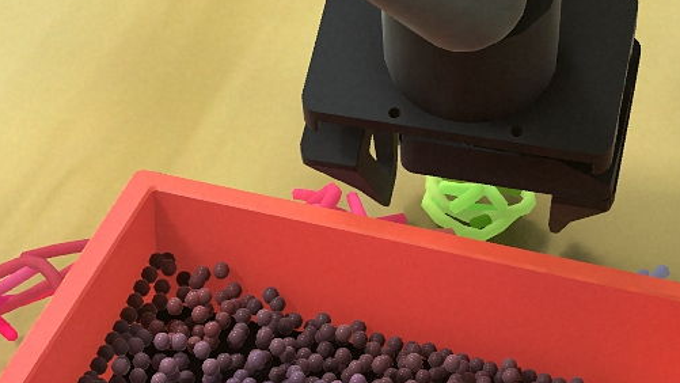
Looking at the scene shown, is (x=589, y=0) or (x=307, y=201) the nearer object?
(x=589, y=0)

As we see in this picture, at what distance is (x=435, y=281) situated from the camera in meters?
0.817

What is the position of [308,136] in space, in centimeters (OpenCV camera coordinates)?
(-1.0, -1.8, 84.8)

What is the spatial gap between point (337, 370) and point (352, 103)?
86 millimetres

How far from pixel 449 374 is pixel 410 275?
0.035m

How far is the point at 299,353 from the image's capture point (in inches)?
32.32

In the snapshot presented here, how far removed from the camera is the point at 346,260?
0.823 meters

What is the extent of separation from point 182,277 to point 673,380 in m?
0.165

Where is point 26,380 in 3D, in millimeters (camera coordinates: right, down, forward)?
(-93, 56, 753)

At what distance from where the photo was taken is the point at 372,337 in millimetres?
832

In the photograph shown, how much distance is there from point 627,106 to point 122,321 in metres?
0.181

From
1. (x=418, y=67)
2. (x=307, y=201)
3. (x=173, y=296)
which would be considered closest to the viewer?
(x=418, y=67)

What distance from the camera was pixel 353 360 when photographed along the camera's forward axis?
2.656 feet

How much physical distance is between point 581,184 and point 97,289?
0.528 ft

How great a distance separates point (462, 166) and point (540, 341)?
0.207 ft

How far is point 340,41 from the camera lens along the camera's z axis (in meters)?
0.832

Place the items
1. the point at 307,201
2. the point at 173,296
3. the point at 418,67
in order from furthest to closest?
1. the point at 307,201
2. the point at 173,296
3. the point at 418,67

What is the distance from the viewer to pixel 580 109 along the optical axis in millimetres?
814

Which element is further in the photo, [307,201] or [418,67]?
[307,201]

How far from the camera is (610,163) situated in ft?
2.678

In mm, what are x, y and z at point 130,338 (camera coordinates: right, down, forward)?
(-67, 47, 811)

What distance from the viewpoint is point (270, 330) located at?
81.6 centimetres

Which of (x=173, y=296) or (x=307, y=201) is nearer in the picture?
(x=173, y=296)
